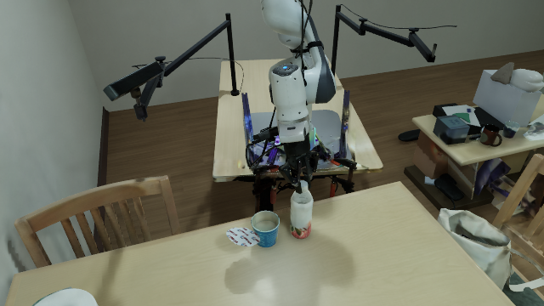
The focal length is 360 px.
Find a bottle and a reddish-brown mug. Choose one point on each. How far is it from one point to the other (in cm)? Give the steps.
Bottle: pixel (303, 231), depth ≈ 112.5 cm
Reddish-brown mug: pixel (485, 139), depth ≈ 205.6 cm
Difference across the image ≈ 116.0 cm
Depth difference = 205.6 - 112.5 = 93.1 cm
Straight-line distance = √(difference across the image² + depth difference²) = √(116.0² + 93.1²) = 148.7 cm
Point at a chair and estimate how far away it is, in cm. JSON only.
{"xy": [57, 213], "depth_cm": 116.6}
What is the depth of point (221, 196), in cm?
243.3
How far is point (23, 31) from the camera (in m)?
1.667
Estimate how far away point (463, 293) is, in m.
0.985
